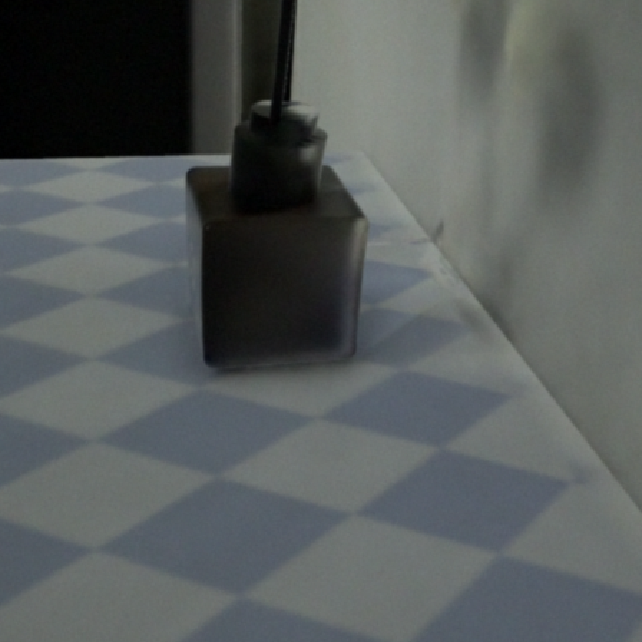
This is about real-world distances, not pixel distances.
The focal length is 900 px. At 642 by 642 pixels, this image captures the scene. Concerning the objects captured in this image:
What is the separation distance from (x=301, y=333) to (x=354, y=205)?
38 mm

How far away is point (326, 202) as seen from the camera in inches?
9.80

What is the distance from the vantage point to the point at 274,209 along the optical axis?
24.2 centimetres

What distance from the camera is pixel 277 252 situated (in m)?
0.24

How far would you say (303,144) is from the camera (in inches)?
9.46

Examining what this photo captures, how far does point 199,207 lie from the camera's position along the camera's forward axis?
24.3cm

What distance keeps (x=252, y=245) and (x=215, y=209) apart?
14mm

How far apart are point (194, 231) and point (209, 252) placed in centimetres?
1.9

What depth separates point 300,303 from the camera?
24.7 cm

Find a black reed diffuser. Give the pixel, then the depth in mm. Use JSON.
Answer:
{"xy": [262, 278], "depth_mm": 241}

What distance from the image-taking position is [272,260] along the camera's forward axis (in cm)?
23.9

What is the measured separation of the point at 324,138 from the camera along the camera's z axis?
9.71 inches

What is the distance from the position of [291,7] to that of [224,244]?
2.40 inches

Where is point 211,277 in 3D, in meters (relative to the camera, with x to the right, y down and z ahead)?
(-0.029, -0.011, 0.238)

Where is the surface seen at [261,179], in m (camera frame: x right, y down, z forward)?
(-0.016, -0.038, 0.241)
